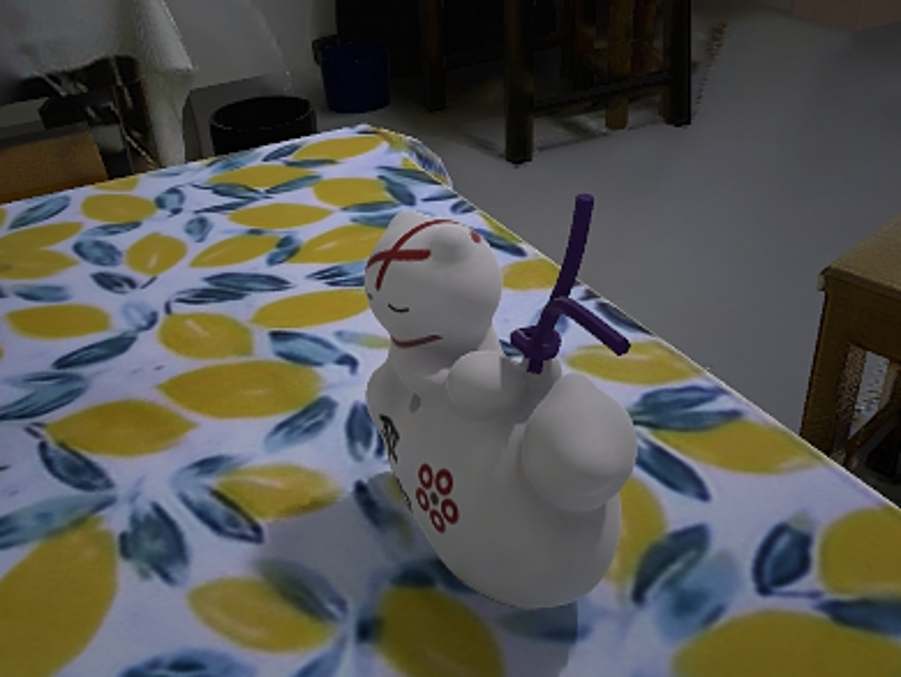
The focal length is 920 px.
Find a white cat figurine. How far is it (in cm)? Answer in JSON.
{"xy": [470, 433], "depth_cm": 27.0}
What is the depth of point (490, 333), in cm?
29.6
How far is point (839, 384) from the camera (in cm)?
109.2
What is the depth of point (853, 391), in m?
1.114
